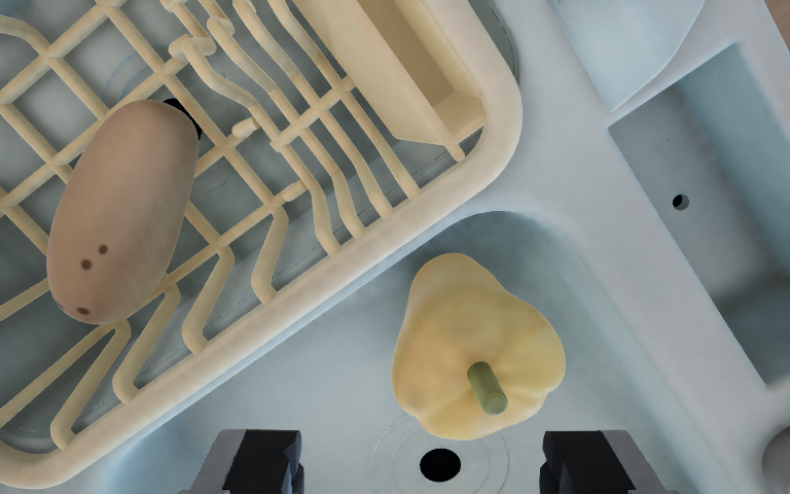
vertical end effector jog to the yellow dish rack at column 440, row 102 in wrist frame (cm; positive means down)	-6.4
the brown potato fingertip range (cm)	11.2
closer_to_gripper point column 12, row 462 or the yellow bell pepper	yellow bell pepper
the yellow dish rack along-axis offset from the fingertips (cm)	7.9
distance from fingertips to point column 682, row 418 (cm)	11.0
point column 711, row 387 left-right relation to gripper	right
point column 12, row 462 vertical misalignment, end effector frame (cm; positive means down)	3.5
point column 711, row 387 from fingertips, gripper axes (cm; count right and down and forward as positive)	(8.7, 1.5, 4.6)
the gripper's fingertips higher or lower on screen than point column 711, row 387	lower
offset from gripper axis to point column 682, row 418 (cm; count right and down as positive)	(8.8, 3.4)
